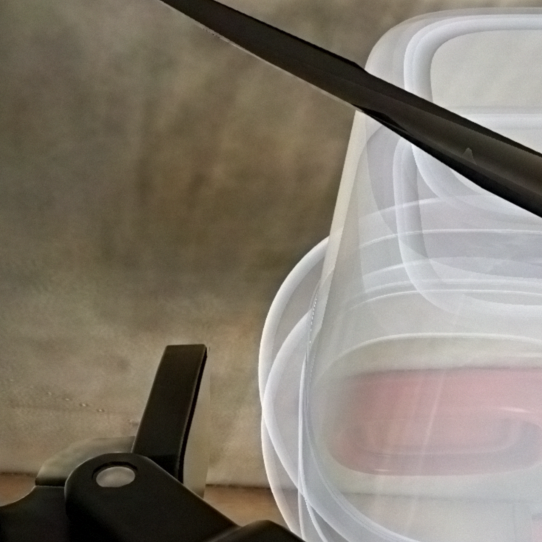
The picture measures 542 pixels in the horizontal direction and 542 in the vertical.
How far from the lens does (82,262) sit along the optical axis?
0.192m

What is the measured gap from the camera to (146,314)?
0.707ft

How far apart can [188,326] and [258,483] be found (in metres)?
0.154

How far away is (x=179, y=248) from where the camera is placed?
185 millimetres

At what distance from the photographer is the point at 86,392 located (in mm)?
267

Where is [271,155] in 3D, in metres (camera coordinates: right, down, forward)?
(0.000, -0.019, 0.155)

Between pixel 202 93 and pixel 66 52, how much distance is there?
0.81 inches

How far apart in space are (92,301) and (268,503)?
0.176 meters

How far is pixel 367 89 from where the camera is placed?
0.209 feet

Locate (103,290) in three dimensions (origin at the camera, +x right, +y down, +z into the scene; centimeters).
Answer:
(-3.7, 0.4, 20.5)

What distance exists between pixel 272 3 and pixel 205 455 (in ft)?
0.231

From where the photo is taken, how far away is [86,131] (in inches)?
5.91

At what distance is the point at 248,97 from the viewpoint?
0.141 metres

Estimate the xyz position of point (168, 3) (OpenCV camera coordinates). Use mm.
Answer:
(-7, -19, 65)

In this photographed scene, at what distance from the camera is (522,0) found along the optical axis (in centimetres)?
12.0

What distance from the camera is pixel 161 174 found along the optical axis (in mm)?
161
